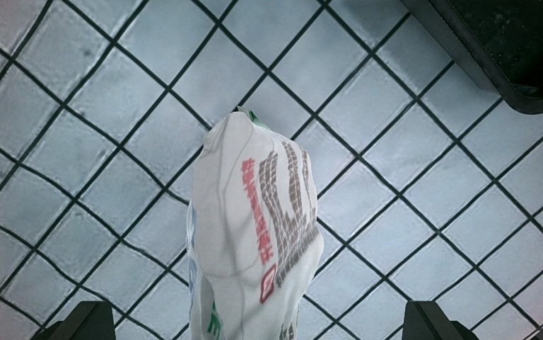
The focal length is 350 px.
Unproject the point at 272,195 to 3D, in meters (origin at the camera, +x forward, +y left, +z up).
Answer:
(0.094, 0.000, -0.007)

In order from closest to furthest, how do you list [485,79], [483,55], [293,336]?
[293,336], [483,55], [485,79]

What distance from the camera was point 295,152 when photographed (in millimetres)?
114

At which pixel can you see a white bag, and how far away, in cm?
[262, 224], 8.4 cm

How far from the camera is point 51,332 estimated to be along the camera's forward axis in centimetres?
9.0

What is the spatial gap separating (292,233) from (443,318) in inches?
1.76

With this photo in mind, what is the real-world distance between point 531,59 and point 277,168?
188 mm

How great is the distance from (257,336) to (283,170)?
4.5 cm

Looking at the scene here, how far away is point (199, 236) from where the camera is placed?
0.07m

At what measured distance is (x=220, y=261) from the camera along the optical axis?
7.1 centimetres

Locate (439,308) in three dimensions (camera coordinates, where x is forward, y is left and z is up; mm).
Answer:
(93, -45, -37)

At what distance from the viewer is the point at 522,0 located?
19.1 cm

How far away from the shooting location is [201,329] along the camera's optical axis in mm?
102

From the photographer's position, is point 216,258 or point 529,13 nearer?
point 216,258

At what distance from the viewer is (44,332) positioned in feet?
0.30

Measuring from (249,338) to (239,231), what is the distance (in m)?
0.03

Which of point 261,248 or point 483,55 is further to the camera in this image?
point 483,55

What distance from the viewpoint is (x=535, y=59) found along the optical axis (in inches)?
7.83
